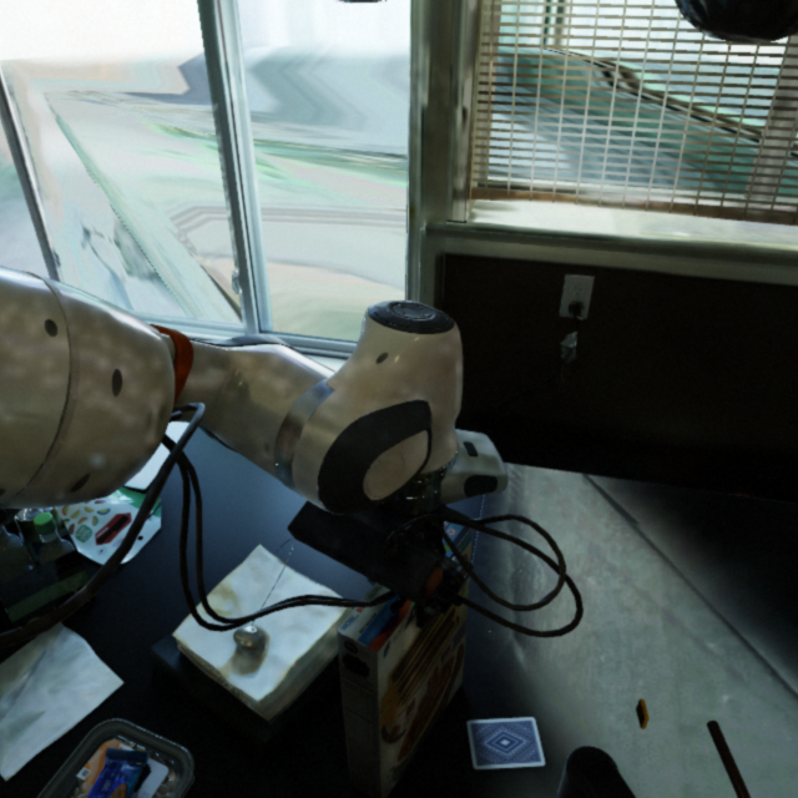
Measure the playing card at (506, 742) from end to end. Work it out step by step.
Real span ≈ 8.8 cm
Opposite edges: (470, 745), (539, 741)
Span in the image = sqrt((539 - 470)^2 + (745 - 741)^2) = 69 px
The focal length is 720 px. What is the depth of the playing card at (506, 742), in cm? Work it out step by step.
Distance from the camera = focal length * real span / span in the image = 720 * 8.8 / 69 = 91.8 cm
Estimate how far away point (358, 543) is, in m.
0.593
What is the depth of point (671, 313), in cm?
164.8
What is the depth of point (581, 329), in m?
1.724
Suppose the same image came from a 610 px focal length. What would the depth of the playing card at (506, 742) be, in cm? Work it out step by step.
Distance from the camera = focal length * real span / span in the image = 610 * 8.8 / 69 = 77.8 cm
